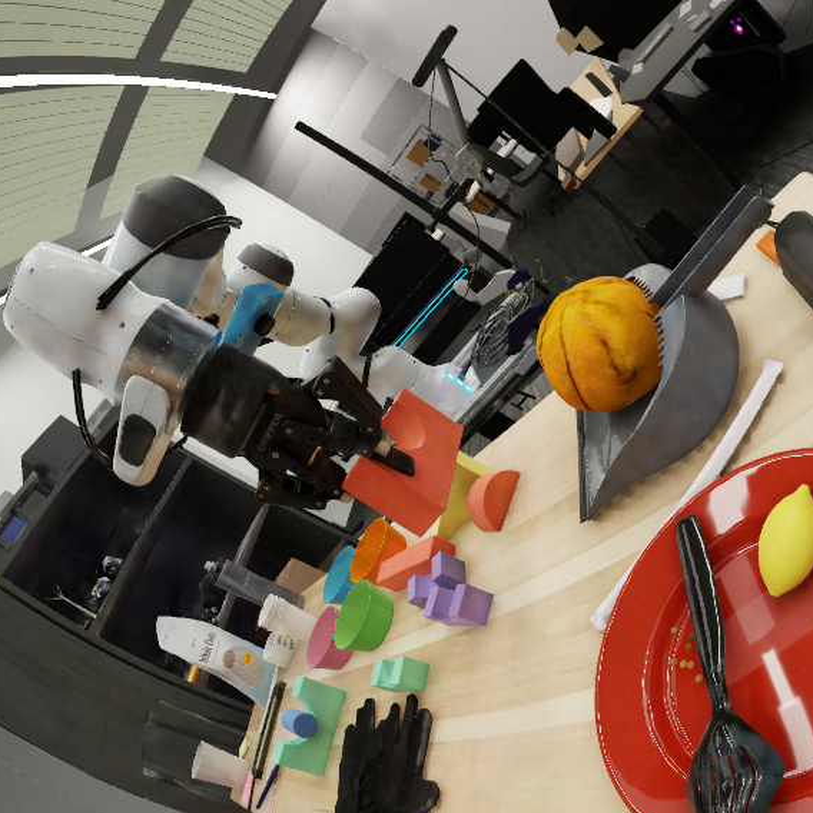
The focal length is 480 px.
Determine the length of the red half round block @ (490, 498).
A: 75 mm
B: 138 mm
Answer:
A
which of the grey dustpan and the red half round block @ (490, 498) does the camera see from farther away
A: the red half round block
B: the grey dustpan
Answer:
A
Which has more distance from the camera: the red block @ (387, 491) or the black glove @ (365, 750)?
A: the black glove
B: the red block
Answer:
A
